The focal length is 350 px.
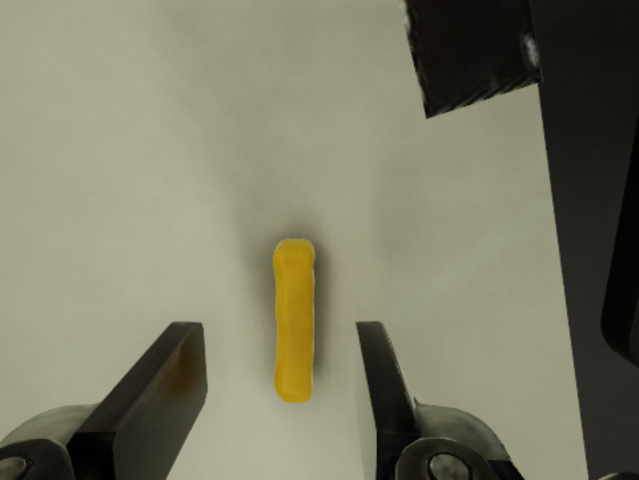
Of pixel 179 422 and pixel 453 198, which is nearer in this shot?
pixel 179 422

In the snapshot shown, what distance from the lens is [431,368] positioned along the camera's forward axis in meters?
0.12

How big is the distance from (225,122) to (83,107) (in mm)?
43

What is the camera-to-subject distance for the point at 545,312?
0.12m

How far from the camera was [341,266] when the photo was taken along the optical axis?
116mm

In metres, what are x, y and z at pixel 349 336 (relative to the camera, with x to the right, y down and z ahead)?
(0.011, 0.034, 0.122)

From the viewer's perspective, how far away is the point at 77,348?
0.12 metres

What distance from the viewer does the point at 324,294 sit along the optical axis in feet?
0.39

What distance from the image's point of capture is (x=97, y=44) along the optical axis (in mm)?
102

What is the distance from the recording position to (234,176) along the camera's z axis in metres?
0.11

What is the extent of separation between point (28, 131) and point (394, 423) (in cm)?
12.9

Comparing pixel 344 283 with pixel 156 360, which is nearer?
pixel 156 360

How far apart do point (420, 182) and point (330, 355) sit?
67mm

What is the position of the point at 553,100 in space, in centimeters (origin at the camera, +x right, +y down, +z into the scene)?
(55.7, -33.0, 82.9)

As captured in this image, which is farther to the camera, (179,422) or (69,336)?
(69,336)

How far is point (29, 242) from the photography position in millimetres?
116

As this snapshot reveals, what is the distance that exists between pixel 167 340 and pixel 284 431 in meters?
0.08
